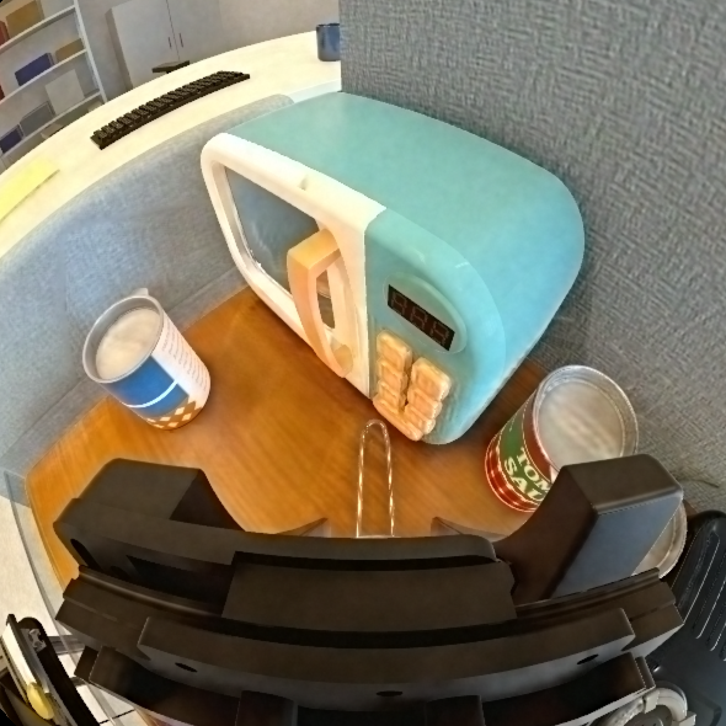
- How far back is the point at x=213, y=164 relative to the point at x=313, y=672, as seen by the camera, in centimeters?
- 16.5 centimeters.
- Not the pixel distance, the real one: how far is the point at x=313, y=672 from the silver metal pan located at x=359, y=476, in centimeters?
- 18.0 centimeters.
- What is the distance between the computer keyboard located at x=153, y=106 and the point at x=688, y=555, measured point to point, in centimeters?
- 100.8 centimeters.
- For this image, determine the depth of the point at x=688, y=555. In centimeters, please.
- 13.8 centimeters.
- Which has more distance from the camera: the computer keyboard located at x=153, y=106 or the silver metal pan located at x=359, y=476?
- The computer keyboard.
